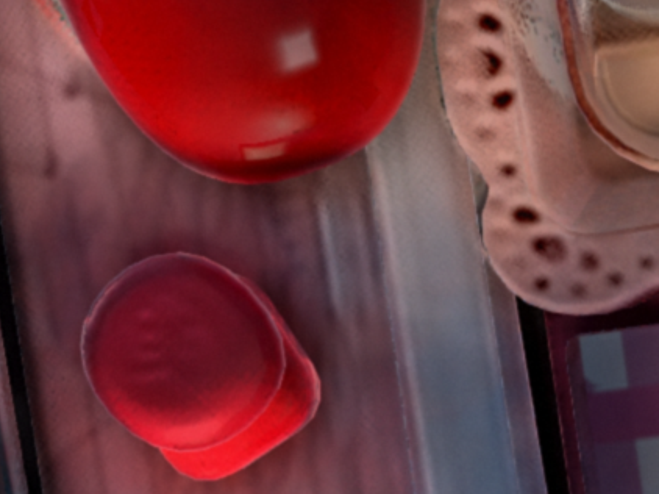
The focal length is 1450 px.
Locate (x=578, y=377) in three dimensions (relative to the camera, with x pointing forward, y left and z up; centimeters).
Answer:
(25.9, -4.5, -2.4)

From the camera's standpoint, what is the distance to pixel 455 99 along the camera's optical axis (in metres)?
0.267

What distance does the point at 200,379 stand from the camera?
248 millimetres

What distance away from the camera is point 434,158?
0.273 meters

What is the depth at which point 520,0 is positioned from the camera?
273mm

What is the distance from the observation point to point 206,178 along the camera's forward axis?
27.9 cm

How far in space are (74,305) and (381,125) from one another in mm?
72

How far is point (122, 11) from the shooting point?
0.248 metres

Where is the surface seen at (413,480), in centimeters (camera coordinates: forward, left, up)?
(27.1, -1.6, -4.4)

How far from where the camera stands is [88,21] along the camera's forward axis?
0.828 feet

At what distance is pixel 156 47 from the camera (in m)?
0.247

